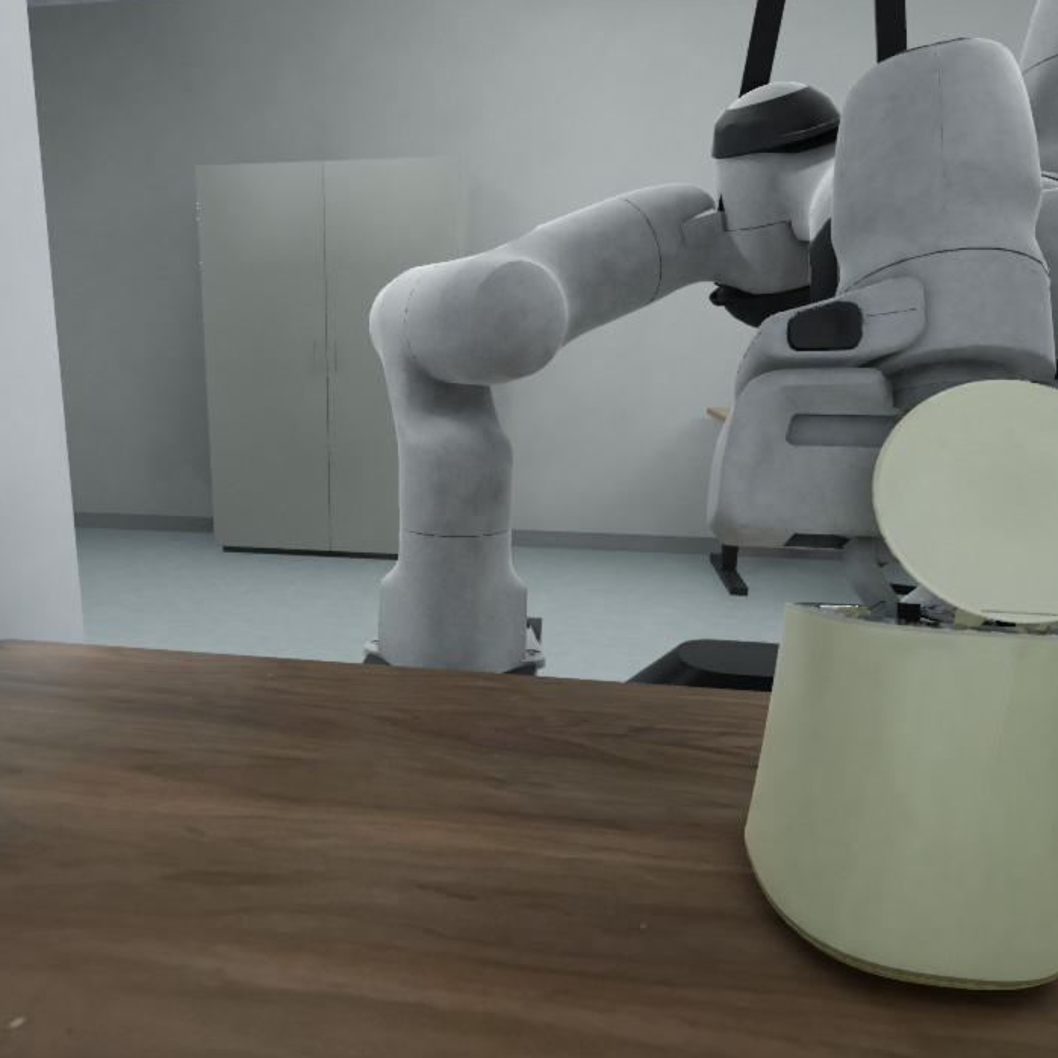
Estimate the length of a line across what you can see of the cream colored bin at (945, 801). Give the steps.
True size ≈ 25.0 cm
Edge pixels: (888, 971), (1010, 380)
Size in the image = √((1010 - 888)² + (971 - 380)²) = 603 px
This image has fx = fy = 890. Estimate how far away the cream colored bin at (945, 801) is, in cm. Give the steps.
Distance from the camera = focal length · true size / size in the image = 890 · 25.0 / 603 = 36.9 cm
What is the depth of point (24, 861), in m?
0.477
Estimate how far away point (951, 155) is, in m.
0.396
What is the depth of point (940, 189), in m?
0.398
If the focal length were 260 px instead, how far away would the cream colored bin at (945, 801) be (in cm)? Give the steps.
Distance from the camera = focal length · true size / size in the image = 260 · 25.0 / 603 = 10.8 cm
